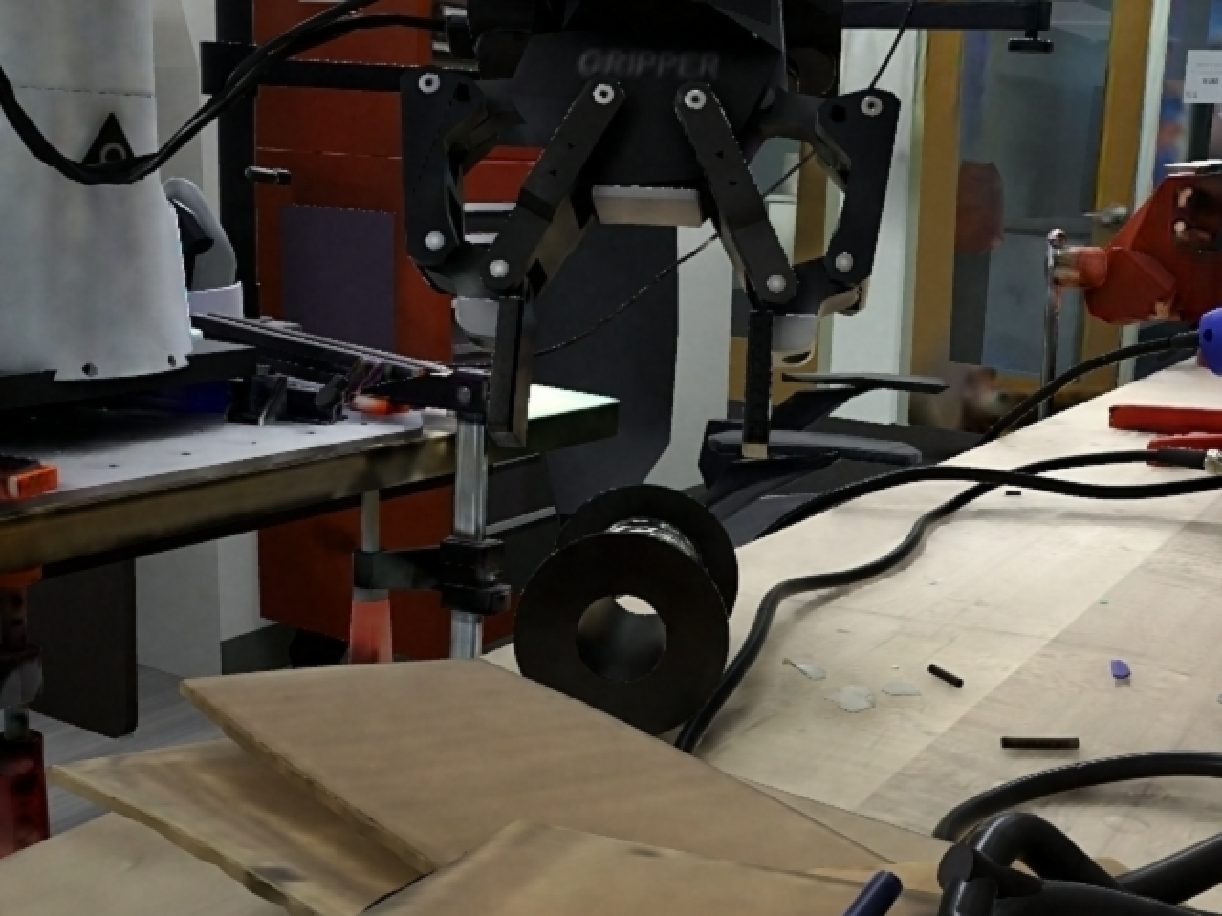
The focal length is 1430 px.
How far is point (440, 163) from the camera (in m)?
0.396
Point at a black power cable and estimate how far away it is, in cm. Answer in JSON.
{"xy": [1085, 492], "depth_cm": 62.4}
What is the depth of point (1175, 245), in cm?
112.9
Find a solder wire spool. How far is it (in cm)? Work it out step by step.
Pixel: (647, 540)
Opposite edges: (546, 558), (728, 642)
Apparent span = sqrt((728 - 546)^2 + (642 - 558)^2) = 200 px
Physical span ≈ 5.0 cm
Distance from the camera = focal length * physical span / apparent span = 1430 * 5.0 / 200 = 35.8 cm
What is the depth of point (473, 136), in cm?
41.0
